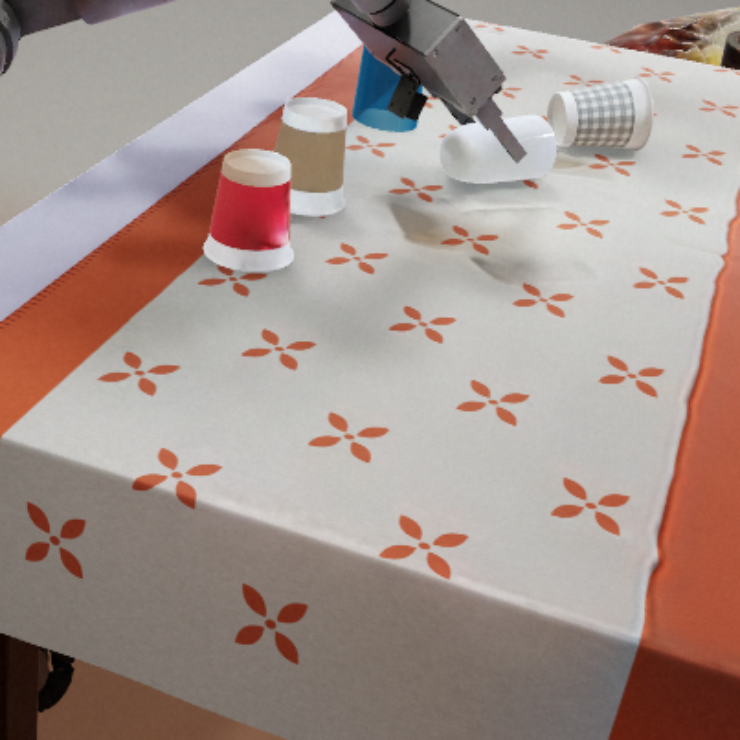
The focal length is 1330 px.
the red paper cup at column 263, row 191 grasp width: 6 centimeters
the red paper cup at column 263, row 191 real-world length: 10 centimeters
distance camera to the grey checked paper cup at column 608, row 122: 134 centimeters
